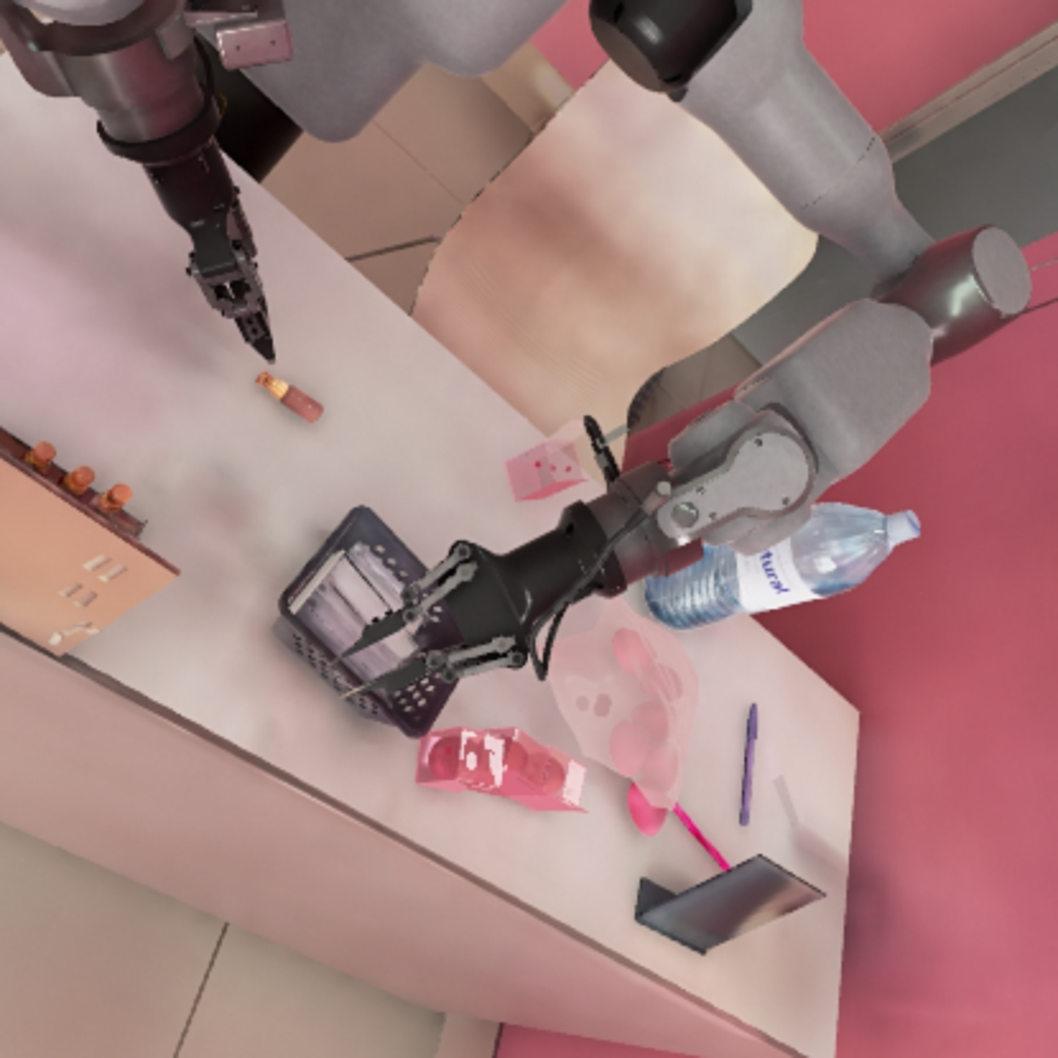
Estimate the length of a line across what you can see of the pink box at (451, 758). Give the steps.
Physical span ≈ 7.2 cm
Edge pixels: (418, 755), (501, 763)
Span in the image = √((501 − 418)² + (763 − 755)²) = 83 px
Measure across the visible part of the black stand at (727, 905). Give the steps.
Physical span ≈ 17.1 cm
Edge pixels: (640, 922), (817, 888)
Span in the image = √((817 − 640)² + (922 − 888)²) = 180 px
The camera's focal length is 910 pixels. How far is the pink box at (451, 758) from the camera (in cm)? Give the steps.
Distance = focal length × physical span / span in the image = 910 × 7.2 / 83 = 78.9 cm
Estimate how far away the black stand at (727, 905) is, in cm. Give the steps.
Distance = focal length × physical span / span in the image = 910 × 17.1 / 180 = 86.5 cm
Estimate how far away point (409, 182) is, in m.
2.110
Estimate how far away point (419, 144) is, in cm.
217.0
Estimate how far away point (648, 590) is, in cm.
100.2
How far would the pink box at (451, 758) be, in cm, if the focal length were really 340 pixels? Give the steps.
Distance = focal length × physical span / span in the image = 340 × 7.2 / 83 = 29.5 cm
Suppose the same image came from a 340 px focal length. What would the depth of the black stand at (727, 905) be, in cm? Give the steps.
Distance = focal length × physical span / span in the image = 340 × 17.1 / 180 = 32.3 cm
